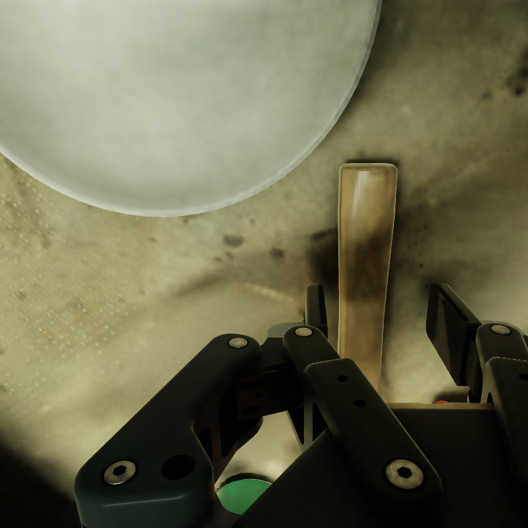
Prompt: Horizontally speaking, is point x=477, y=90 right of the tool tip? Return JSON.
Response: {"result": true}

Prompt: left or right for point x=473, y=269
Return JSON.
Response: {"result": "right"}

Prompt: remaining fingertip advance to the wooden handle seen at x=364, y=198? Measure in cm. Return JSON.
Response: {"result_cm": 2.0}

Prompt: Give the lateral move that would center the gripper on the wooden handle seen at x=364, y=198. Measure in cm. Return JSON. Count right as positive.
Response: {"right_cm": -0.3}

Prompt: How much up or down, in tool terms, separates the jaws' aim from the wooden handle seen at x=364, y=198? Measure in cm. Return JSON. Count up as positive.
Response: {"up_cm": 3.9}

Prompt: Distance of point x=473, y=269 from the lens? Measure in cm. Return JSON.
Response: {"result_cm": 20.5}

